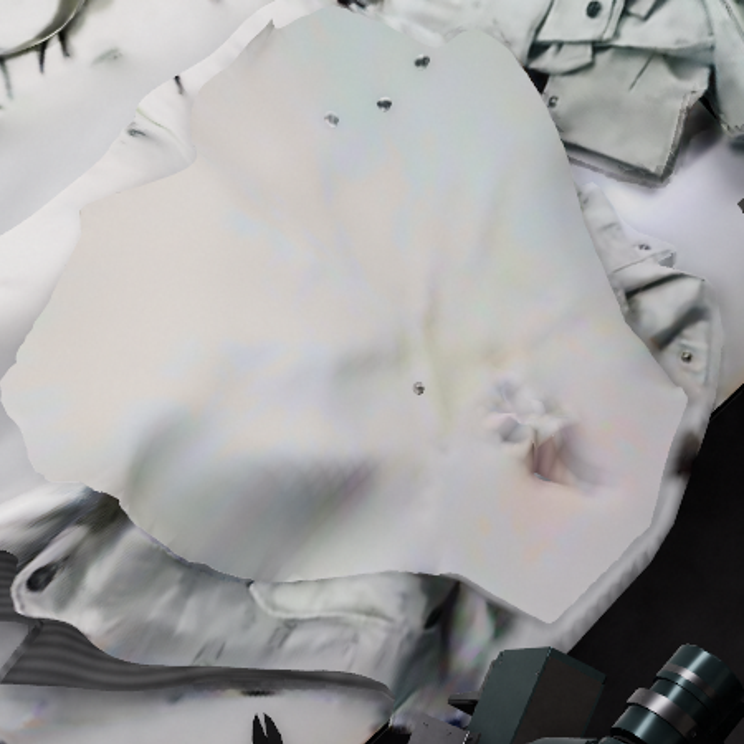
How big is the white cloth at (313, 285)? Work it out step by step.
True size ≈ 51.9 cm
Edge pixels: (117, 193), (667, 452)
Size in pixels = sqrt((667 - 117)^2 + (452 - 193)^2) = 608 px
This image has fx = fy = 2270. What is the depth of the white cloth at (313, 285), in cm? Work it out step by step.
Distance = focal length * true size / size in pixels = 2270 * 51.9 / 608 = 193.8 cm
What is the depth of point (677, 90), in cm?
206.1
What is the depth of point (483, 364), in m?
1.913
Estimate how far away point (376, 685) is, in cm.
184.5
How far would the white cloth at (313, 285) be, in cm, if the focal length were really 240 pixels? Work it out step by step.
Distance = focal length * true size / size in pixels = 240 * 51.9 / 608 = 20.5 cm
